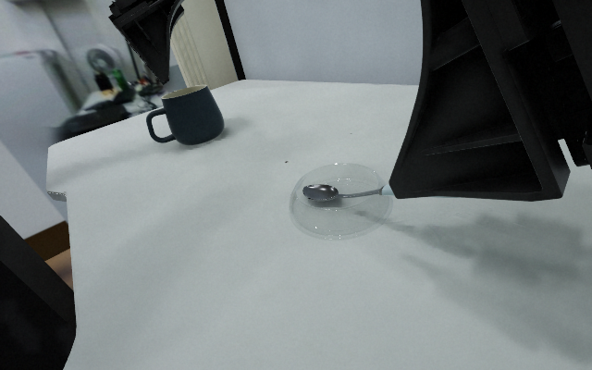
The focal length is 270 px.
| the cup at x=185, y=109 breadth | 12.2 cm. |
| the spoon range from camera | 26.9 cm. |
| distance from the spoon at x=320, y=194 to the cup at x=185, y=109 | 30.4 cm. |
| depth to the cup at x=185, y=109 | 44.9 cm. |
